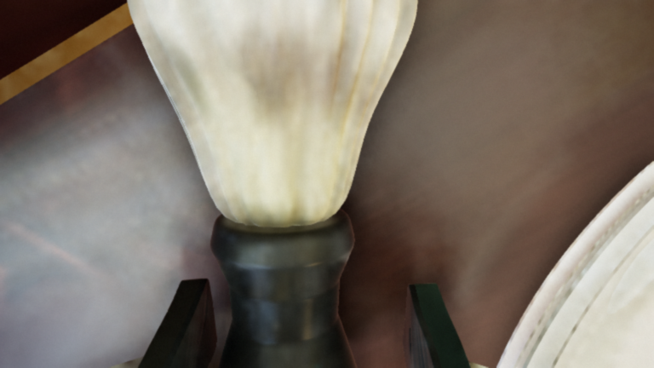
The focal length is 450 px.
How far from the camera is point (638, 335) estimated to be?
0.294ft

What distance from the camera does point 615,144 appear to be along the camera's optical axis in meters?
0.12

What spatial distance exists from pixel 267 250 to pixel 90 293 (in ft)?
0.23

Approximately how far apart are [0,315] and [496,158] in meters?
0.15

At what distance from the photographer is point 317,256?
0.294 ft

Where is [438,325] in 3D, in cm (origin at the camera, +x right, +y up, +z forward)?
(2.4, -3.0, 9.6)

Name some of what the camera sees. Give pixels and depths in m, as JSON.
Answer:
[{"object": "white plate", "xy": [645, 219], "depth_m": 0.094}]

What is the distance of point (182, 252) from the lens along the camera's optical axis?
0.12m

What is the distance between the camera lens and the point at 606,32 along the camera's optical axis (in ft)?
0.38

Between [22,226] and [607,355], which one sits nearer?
[607,355]

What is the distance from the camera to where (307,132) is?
0.09 metres

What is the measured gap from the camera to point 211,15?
7.8 cm

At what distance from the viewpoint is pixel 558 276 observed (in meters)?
0.11

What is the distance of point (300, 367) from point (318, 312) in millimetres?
12

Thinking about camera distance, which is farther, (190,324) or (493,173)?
(493,173)

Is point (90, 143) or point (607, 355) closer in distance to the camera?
point (607, 355)

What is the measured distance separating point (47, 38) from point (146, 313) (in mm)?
77

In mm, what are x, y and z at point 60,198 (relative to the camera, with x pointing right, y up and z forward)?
(-72, -4, 122)
